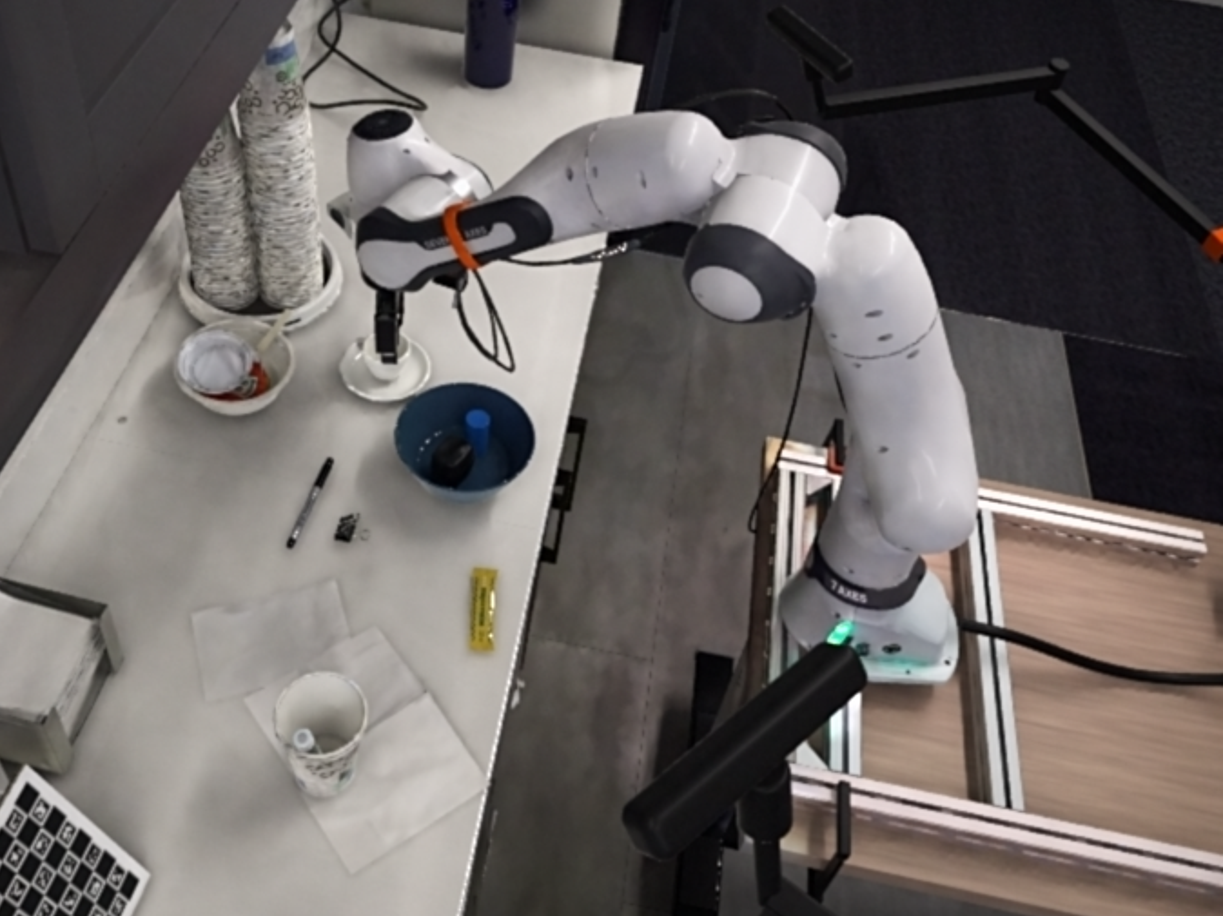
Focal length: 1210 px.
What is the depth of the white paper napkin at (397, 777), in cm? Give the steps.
True size ≈ 16.5 cm
Opposite edges: (321, 827), (459, 738)
Size in the image = sqrt((459 - 321)^2 + (827 - 738)^2) = 164 px
Distance = focal length * true size / size in the image = 1210 * 16.5 / 164 = 121.7 cm
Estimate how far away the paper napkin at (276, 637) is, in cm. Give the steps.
True size ≈ 16.6 cm
Opposite edges: (197, 657), (346, 620)
Size in the image = sqrt((346 - 197)^2 + (657 - 620)^2) = 154 px
Distance = focal length * true size / size in the image = 1210 * 16.6 / 154 = 130.4 cm
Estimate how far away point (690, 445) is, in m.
2.728
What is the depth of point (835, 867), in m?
1.316
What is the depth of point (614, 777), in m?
2.170
